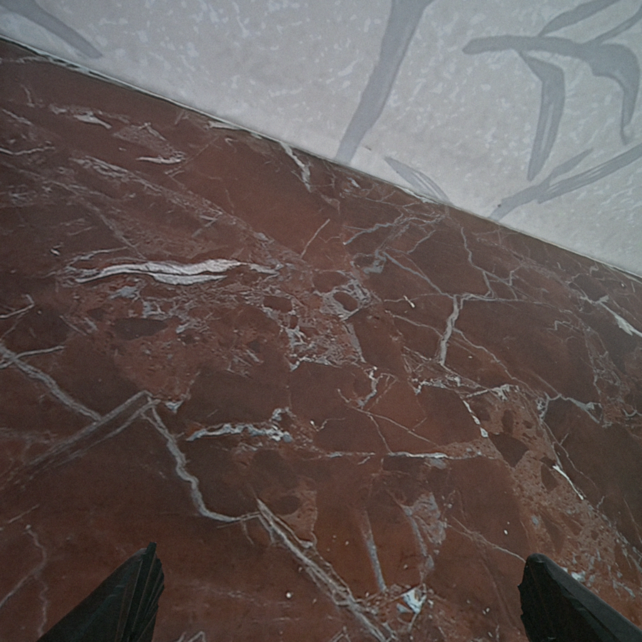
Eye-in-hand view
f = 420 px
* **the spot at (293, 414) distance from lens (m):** 0.243
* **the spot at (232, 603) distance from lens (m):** 0.181
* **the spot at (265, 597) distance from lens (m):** 0.187
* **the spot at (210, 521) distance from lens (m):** 0.196
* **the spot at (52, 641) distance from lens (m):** 0.062
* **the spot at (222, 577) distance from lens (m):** 0.185
